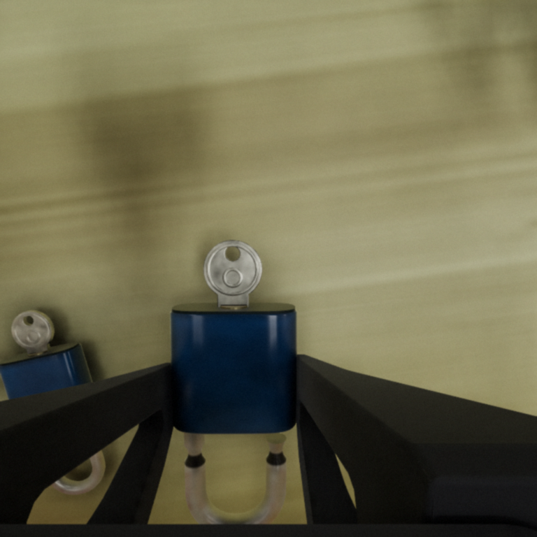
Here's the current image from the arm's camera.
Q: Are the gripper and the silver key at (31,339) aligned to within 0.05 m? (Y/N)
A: N
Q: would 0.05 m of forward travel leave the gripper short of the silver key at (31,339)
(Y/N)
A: N
